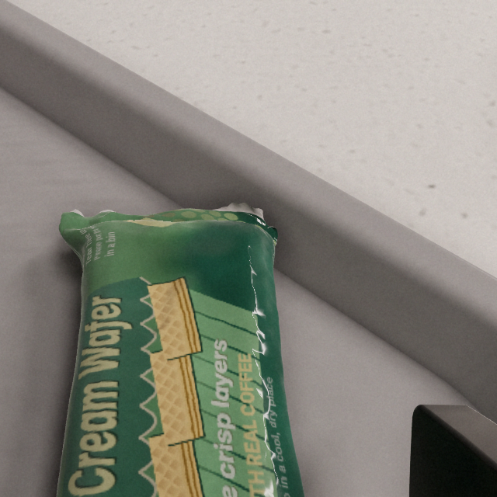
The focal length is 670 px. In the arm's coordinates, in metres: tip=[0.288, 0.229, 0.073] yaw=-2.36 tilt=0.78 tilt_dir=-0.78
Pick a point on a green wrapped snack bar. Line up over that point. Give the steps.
Green wrapped snack bar: at (148, 373)
Going straight down, the gripper lands at: (178, 470)
Gap right in the picture: about -0.005 m
Gap up in the picture: about 0.016 m
Picture right, in the arm's axes = (cos(yaw), sin(yaw)) = (cos(-2.36), sin(-2.36)) = (-0.710, -0.704)
Picture up, in the arm's axes = (-sin(yaw), cos(yaw)) = (0.704, -0.710)
Move = gap right * picture right + gap up * picture up = -0.005 * (-0.710, -0.704) + 0.016 * (0.704, -0.710) = (0.015, -0.008) m
Goal = tip + move = (0.288, 0.229) + (0.015, -0.008) = (0.303, 0.221) m
Length of the move = sqrt(0.015^2 + (-0.008)^2) = 0.017 m
Lined up already (within 0.02 m)? 0.017 < 0.02, so yes
